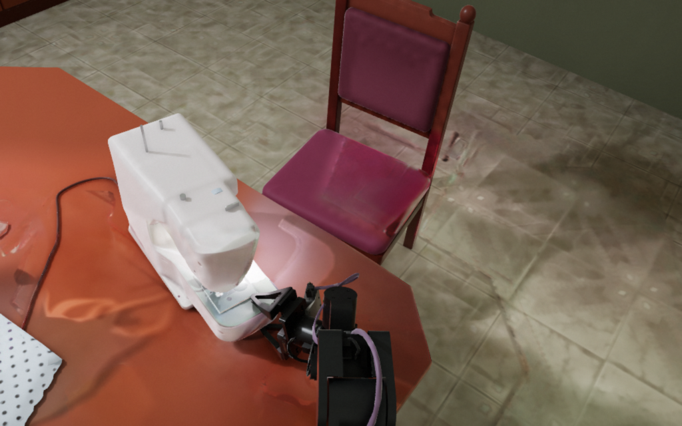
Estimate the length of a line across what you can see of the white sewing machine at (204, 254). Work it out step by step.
Physical span ≈ 43.5 cm
Endpoints: (146, 124), (242, 338)
Apparent span = √((242 − 146)² + (338 − 124)²) = 235 px
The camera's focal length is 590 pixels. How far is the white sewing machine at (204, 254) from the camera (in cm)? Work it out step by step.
Distance = focal length × physical span / apparent span = 590 × 43.5 / 235 = 109.2 cm
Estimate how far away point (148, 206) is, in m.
1.043
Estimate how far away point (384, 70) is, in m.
1.878
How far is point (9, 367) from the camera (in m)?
1.044
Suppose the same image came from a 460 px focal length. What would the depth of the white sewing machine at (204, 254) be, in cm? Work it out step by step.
Distance = focal length × physical span / apparent span = 460 × 43.5 / 235 = 85.1 cm
